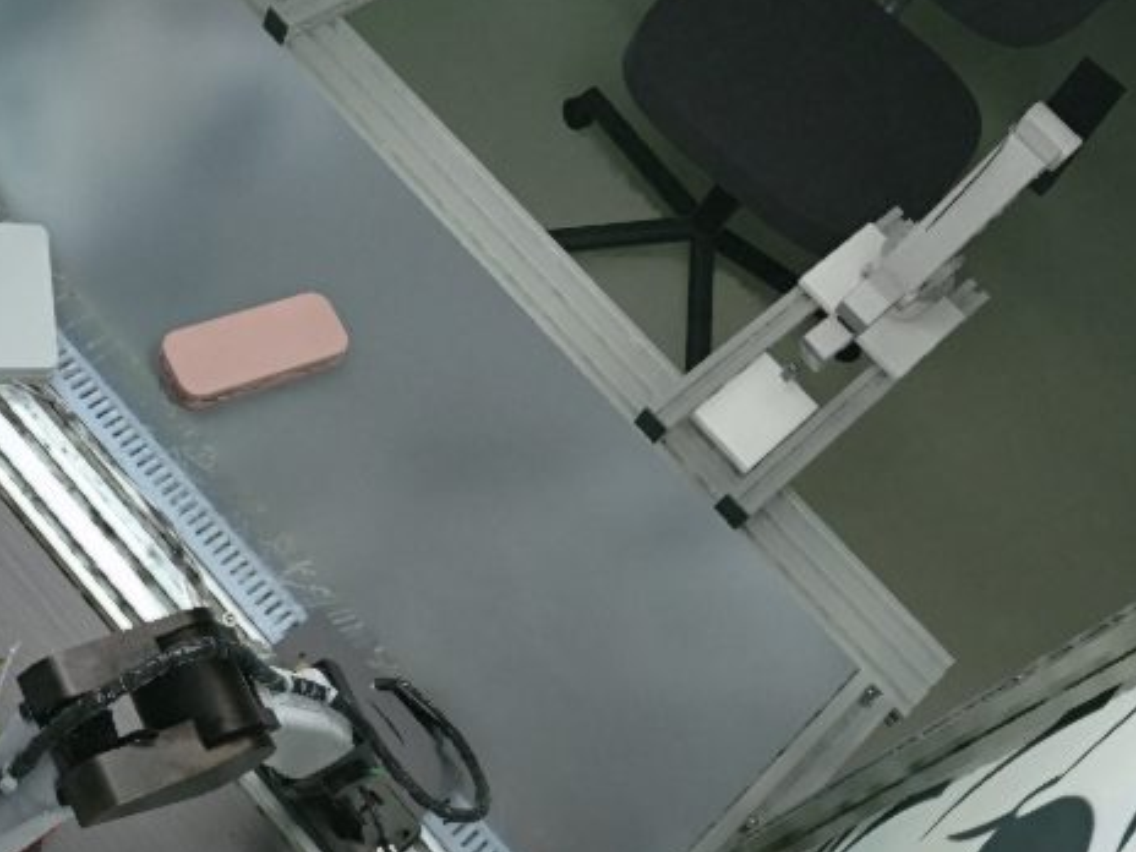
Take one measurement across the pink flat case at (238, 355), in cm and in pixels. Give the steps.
True size ≈ 16.8 cm
Edge pixels: (164, 377), (341, 325)
Size in pixels = √((341 − 164)² + (377 − 325)²) = 184 px
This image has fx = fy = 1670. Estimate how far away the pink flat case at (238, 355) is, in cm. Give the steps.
Depth = focal length × true size / size in pixels = 1670 × 16.8 / 184 = 152.5 cm
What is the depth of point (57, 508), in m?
1.357
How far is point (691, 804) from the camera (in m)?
1.401
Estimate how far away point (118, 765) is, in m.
0.887
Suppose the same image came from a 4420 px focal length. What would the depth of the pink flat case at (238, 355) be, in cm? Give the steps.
Depth = focal length × true size / size in pixels = 4420 × 16.8 / 184 = 403.6 cm
